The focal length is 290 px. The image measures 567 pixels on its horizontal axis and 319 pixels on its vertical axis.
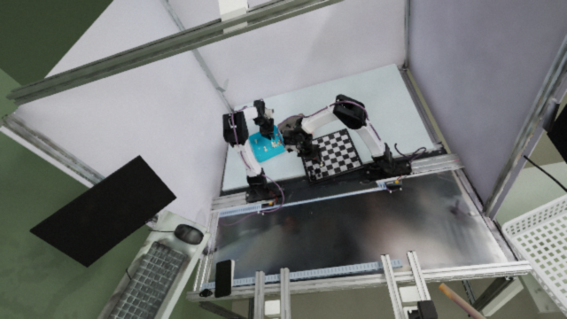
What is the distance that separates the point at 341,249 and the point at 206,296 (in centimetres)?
59.9

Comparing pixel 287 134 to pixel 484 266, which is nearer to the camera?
pixel 484 266

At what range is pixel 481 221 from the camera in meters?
1.096

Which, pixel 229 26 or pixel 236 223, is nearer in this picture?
pixel 229 26

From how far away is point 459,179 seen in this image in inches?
48.32

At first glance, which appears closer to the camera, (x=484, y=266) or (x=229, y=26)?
(x=229, y=26)

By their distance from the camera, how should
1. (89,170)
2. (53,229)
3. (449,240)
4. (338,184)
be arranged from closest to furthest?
1. (53,229)
2. (89,170)
3. (449,240)
4. (338,184)

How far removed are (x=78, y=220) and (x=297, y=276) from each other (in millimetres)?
784

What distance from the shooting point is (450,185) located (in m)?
1.215

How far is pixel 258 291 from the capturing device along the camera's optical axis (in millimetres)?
1137

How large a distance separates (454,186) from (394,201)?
0.252m

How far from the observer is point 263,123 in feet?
4.954

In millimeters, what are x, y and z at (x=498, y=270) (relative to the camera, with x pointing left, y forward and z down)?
(-717, 952, 371)

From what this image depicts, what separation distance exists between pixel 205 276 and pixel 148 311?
1.368 ft

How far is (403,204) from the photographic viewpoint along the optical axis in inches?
48.37

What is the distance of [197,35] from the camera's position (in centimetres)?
55.9

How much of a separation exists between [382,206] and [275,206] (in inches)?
19.86

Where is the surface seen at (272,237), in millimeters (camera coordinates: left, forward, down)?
(51, 1325, 360)

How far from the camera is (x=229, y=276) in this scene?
1224mm

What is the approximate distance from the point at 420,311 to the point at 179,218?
2.693 feet

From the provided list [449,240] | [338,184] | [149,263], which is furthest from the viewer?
[338,184]

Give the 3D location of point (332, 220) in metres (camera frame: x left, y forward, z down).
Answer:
(-0.221, 1.284, 0.273)

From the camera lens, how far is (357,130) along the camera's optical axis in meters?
1.118
